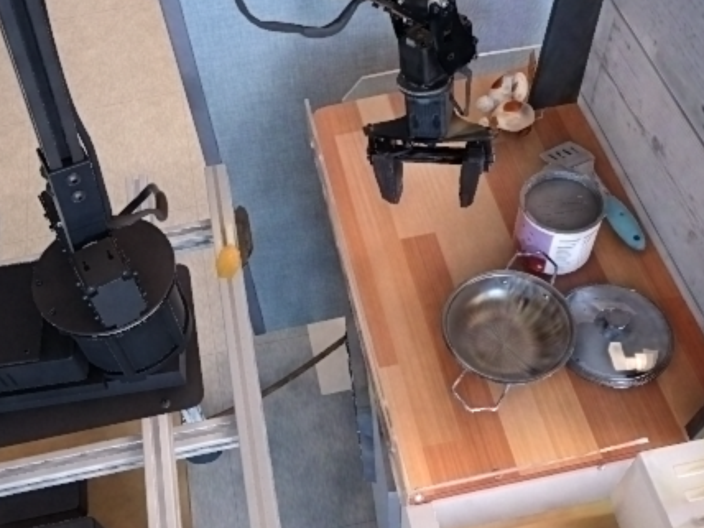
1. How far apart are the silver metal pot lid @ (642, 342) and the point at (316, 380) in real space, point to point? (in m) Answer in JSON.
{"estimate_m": 0.658}
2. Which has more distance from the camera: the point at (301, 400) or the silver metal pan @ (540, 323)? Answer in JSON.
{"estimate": "point at (301, 400)"}
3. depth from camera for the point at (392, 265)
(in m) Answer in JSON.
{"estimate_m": 0.645}
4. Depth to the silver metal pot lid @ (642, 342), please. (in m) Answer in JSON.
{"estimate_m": 0.580}
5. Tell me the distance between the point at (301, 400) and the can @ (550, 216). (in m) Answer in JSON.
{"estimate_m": 0.638}
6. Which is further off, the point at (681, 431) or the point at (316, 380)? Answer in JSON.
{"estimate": "point at (316, 380)"}
